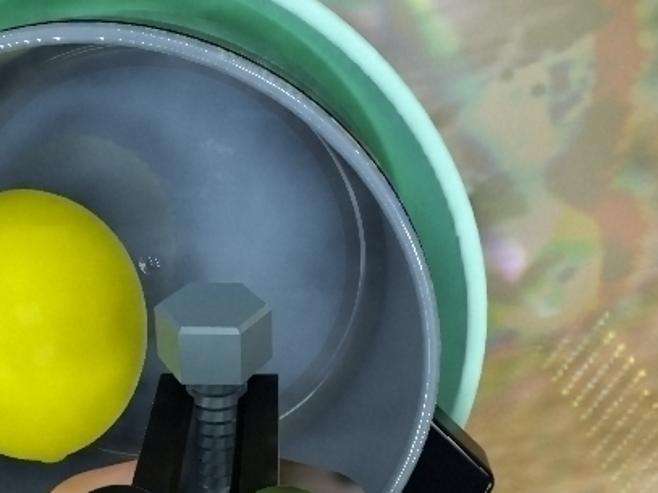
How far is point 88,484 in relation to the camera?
0.428ft

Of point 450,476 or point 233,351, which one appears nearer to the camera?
point 233,351

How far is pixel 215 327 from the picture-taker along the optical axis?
0.456 ft

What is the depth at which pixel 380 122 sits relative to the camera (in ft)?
0.667

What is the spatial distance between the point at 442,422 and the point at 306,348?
0.190 feet

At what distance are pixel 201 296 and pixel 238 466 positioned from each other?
0.030 metres

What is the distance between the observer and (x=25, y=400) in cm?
18.1

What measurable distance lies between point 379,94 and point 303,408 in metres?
0.094

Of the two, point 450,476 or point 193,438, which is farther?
point 450,476

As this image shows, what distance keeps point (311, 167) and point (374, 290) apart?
34 mm

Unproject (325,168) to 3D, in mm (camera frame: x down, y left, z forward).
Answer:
(-18, 1, 218)

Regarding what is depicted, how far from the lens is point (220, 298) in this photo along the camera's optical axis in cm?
14.7

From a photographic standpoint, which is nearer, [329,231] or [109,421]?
[109,421]

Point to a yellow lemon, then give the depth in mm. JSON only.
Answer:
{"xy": [25, 269], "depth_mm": 179}

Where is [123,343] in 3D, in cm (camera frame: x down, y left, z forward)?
(2.0, 4.3, 19.2)

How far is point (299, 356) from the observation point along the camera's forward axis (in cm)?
23.4

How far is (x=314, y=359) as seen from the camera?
0.234 m

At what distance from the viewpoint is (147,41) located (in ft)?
0.495
